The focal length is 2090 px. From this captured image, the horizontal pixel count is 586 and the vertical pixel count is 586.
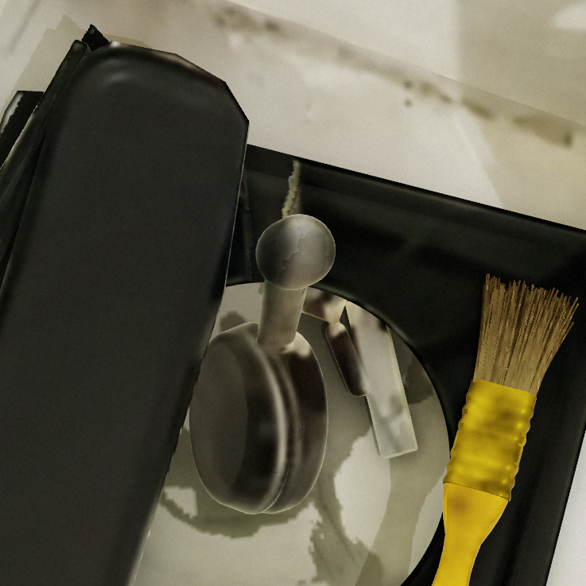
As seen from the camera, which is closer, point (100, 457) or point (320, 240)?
point (320, 240)

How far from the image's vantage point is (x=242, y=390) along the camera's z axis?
2.078 feet

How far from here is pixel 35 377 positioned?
2.098 feet

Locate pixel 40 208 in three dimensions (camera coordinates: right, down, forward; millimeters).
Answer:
(-79, -26, 653)

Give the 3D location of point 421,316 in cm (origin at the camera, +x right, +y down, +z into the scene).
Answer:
(4.0, 0.7, 64.5)

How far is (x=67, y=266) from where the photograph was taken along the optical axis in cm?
64.8

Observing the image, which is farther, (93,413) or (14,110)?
(14,110)

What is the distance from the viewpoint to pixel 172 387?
2.086ft

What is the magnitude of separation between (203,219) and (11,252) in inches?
2.39

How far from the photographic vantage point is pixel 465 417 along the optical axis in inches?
24.79

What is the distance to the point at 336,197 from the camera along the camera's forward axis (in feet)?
2.201

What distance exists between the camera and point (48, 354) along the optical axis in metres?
0.641

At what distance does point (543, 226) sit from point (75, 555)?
0.181 m

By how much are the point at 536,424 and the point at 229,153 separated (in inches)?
5.00

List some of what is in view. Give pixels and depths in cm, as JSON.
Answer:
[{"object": "long black panel", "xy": [76, 315], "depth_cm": 64.4}]

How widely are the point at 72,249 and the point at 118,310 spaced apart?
2.5 cm

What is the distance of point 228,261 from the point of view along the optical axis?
64.6 centimetres
